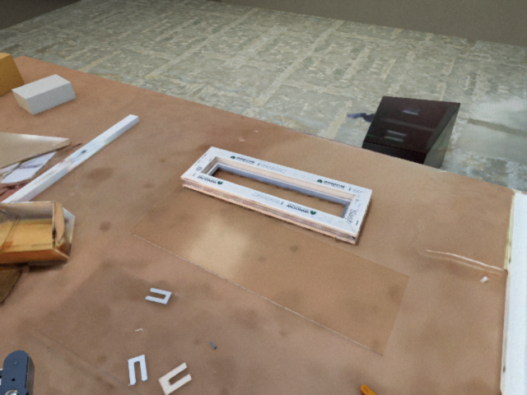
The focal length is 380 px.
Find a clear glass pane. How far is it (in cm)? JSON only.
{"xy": [358, 303], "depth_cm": 80.2}
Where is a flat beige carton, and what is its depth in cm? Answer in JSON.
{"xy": [14, 158], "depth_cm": 116.3}
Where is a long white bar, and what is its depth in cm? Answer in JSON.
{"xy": [78, 157], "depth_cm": 117.0}
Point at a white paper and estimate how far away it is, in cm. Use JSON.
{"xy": [19, 175], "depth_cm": 113.5}
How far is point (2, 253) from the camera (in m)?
0.830
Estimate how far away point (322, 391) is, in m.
0.676
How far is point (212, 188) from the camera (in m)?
1.034
